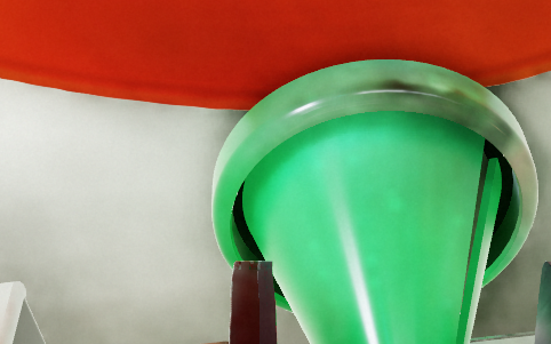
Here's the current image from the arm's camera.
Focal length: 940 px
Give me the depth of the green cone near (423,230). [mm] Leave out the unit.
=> 176
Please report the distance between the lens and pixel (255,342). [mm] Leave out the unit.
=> 135
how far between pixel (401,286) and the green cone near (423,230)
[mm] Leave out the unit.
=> 12
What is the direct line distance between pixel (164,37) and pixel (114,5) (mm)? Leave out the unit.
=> 11
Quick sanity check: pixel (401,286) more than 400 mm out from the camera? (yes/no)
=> no
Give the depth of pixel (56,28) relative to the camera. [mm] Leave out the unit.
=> 183
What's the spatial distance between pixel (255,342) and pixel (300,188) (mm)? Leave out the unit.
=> 57
